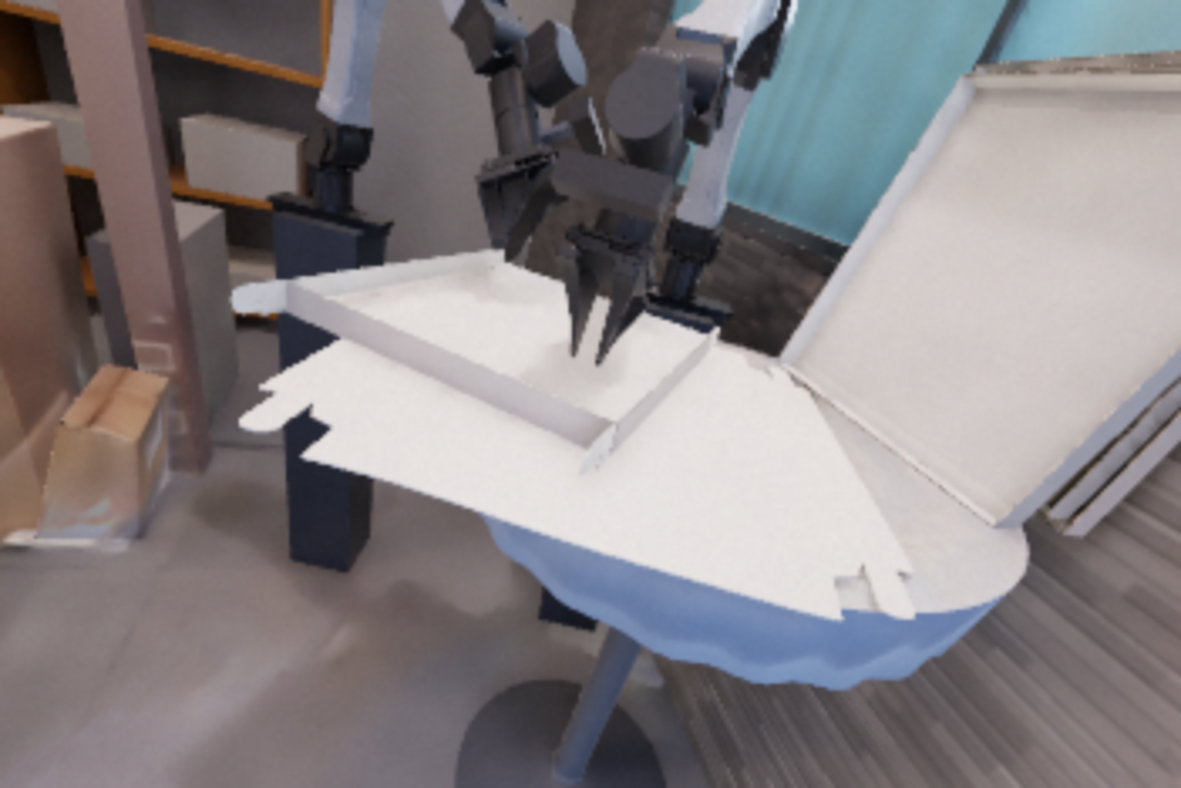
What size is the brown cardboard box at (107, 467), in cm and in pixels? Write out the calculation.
Physical size ≈ 38.8 cm
Edges: (93, 538), (127, 367)
Size in pixels = sqrt((127 - 93)^2 + (538 - 367)^2) = 174 px
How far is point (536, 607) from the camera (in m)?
1.33
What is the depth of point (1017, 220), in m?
0.54
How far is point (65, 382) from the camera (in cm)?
127.3
